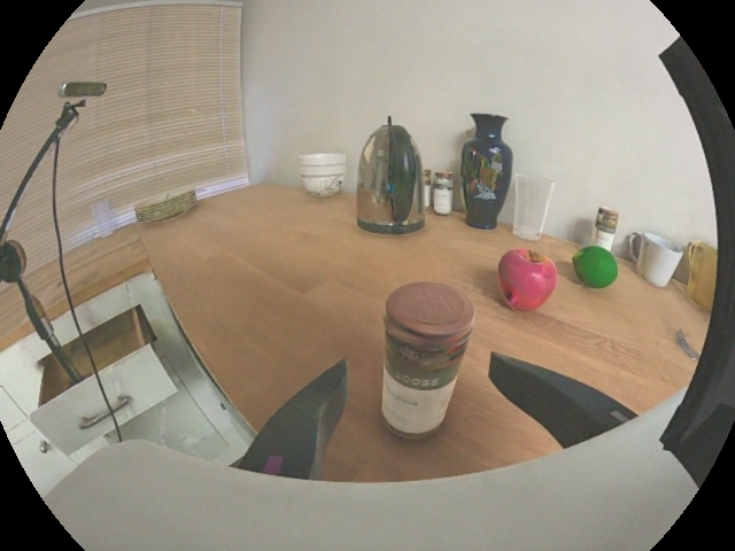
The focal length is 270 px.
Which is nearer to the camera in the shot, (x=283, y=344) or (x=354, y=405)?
(x=354, y=405)

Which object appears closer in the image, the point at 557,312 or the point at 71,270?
the point at 557,312

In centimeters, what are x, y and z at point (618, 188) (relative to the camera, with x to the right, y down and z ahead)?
(54.6, -18.9, 39.1)

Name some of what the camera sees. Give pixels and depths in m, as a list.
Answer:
- clear cup [530, 193]: 0.464 m
- red apple [530, 274]: 0.258 m
- spice jar [412, 410]: 0.149 m
- dark blue vase [480, 165]: 0.491 m
- silver kettle [396, 165]: 0.420 m

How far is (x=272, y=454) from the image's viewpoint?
6.1 cm

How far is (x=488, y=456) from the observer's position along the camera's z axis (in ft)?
0.497

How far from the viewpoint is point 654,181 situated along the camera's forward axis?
0.321 meters

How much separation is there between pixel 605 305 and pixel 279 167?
4.106ft

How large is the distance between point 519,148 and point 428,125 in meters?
0.249

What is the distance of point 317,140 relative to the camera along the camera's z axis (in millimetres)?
920

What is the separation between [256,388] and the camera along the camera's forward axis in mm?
214

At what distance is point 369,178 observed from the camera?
0.502 metres

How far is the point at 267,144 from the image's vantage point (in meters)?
1.132

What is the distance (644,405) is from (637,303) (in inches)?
9.31

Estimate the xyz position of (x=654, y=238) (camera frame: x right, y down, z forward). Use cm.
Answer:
(62.7, -8.2, 35.3)

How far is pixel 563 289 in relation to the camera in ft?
1.110

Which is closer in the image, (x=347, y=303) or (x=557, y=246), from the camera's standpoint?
(x=347, y=303)

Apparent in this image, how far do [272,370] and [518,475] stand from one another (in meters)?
0.234
